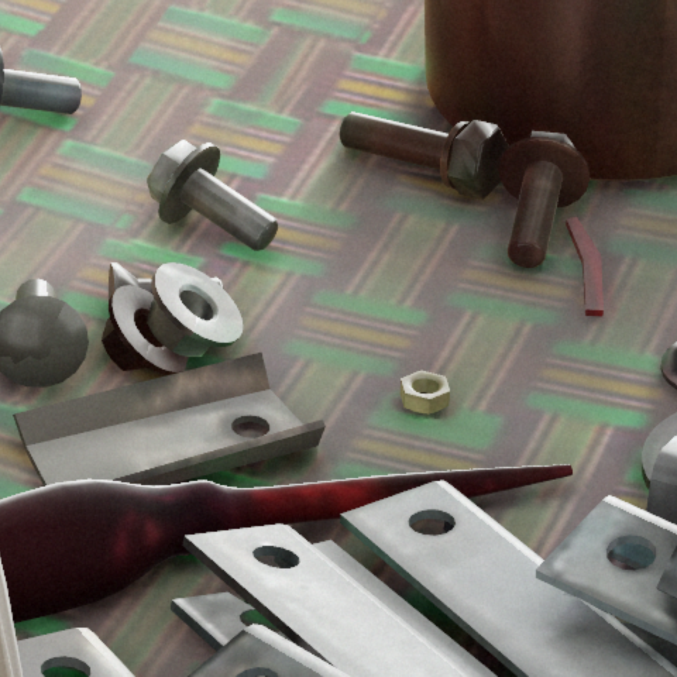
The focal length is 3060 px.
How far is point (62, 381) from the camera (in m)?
0.764
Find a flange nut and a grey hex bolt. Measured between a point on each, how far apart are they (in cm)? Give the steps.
Flange nut: pixel (179, 319), depth ≈ 76.3 cm
Grey hex bolt: pixel (178, 191), depth ≈ 82.1 cm
Offset across the image ≈ 3.5 cm
Depth offset = 82.1 - 76.3 = 5.8 cm
Straight-line distance = sqrt(offset across the image^2 + depth offset^2) = sqrt(3.5^2 + 5.8^2) = 6.8 cm
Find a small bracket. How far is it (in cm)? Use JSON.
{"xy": [154, 426], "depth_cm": 74.6}
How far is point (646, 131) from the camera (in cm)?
83.3
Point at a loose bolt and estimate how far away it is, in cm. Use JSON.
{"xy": [542, 175], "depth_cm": 82.5}
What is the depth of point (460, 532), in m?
0.692
